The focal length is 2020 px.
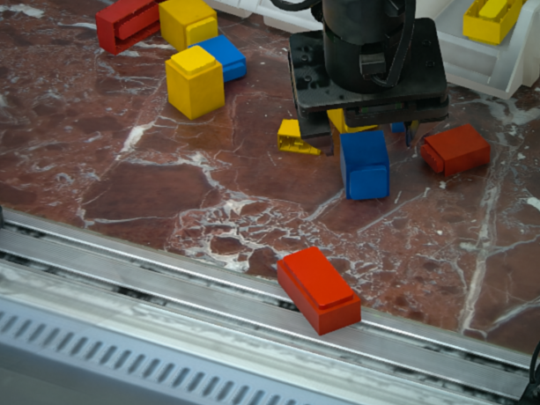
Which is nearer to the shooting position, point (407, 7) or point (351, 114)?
point (407, 7)

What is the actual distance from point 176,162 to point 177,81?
0.233ft

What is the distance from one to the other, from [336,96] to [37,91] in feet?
1.072

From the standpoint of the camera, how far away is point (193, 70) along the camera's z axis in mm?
1536

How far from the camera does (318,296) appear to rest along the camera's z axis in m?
1.353

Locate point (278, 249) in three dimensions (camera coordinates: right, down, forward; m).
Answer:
(0.006, 0.033, 1.432)

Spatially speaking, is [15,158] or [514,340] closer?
[514,340]

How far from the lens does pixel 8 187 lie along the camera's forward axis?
1.501 m

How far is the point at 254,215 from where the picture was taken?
1.464 meters

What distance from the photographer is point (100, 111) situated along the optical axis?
1.573 metres

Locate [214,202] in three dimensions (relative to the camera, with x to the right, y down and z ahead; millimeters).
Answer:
(-41, 0, 1477)

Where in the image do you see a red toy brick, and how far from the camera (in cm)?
[455, 143], 149.6 cm

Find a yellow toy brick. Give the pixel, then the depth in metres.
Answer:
(491, 29), 1.604 metres

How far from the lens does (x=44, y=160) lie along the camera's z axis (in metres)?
1.526

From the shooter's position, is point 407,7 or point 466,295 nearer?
point 407,7

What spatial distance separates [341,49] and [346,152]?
147 millimetres

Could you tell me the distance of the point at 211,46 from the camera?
5.276ft

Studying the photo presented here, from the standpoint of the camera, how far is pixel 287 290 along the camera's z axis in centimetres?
138.8

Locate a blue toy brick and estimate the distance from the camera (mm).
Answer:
[360, 178], 1456 mm

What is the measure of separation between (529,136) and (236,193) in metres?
0.228
